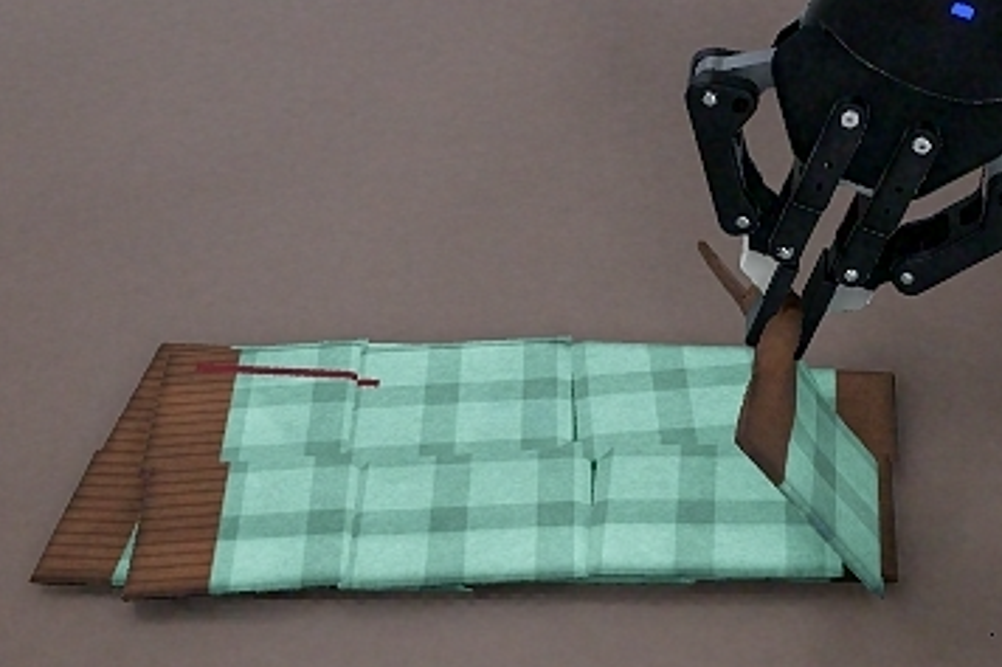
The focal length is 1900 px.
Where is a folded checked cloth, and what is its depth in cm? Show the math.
Position in the image: (544, 429)
Edge pixels: (104, 446), (897, 443)
Size in the image = sqrt((897 - 104)**2 + (446 - 443)**2) = 793 px
True size ~ 31.6 cm
Distance from the camera = focal length * true size / size in the image = 1900 * 31.6 / 793 = 75.7 cm
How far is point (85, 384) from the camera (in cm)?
81.2
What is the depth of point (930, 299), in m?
0.82
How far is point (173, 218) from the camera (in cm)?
91.8
